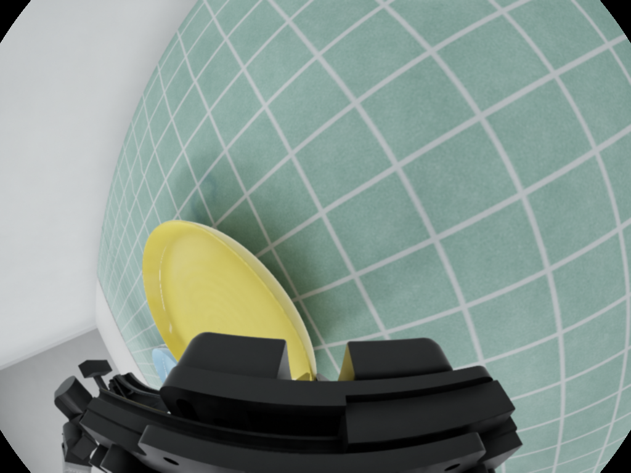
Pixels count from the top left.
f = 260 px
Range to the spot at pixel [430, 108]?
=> 98 millimetres.
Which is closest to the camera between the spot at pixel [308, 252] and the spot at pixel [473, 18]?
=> The spot at pixel [473, 18].
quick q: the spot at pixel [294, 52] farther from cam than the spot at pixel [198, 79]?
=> No.
